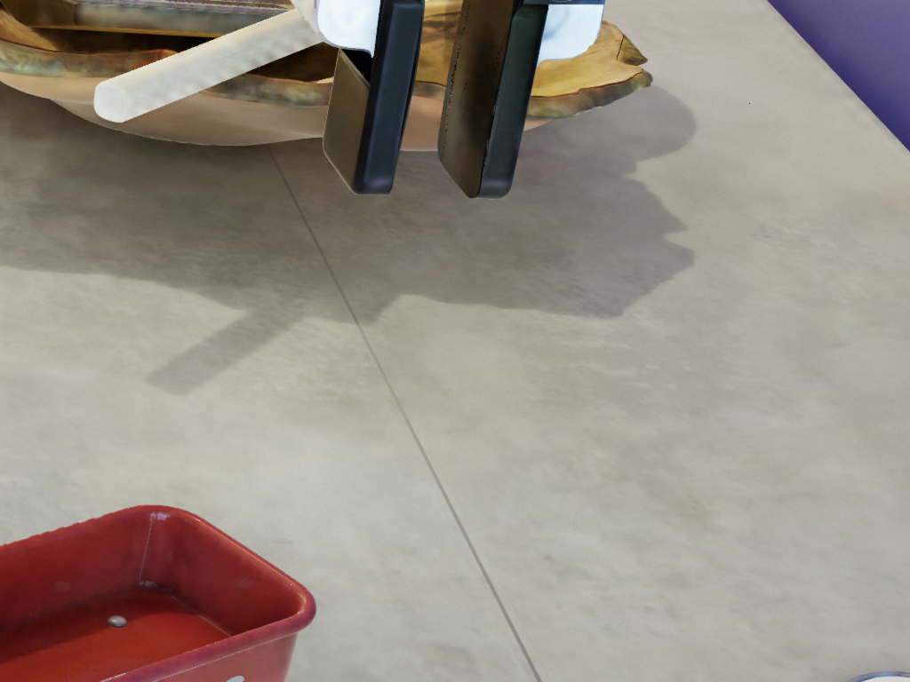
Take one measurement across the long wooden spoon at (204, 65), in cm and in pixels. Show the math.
Actual span ~ 1.1 cm
Edge pixels: (197, 46), (213, 86)
Apparent span = sqrt((213 - 197)**2 + (86 - 46)**2) = 43 px
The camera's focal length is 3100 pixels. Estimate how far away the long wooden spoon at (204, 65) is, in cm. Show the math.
Distance = focal length * actual span / apparent span = 3100 * 1.1 / 43 = 79.3 cm
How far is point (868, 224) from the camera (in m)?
0.942
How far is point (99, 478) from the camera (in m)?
0.708
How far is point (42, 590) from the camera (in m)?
0.597
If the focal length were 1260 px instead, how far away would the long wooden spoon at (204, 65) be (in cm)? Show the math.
Distance = focal length * actual span / apparent span = 1260 * 1.1 / 43 = 32.2 cm
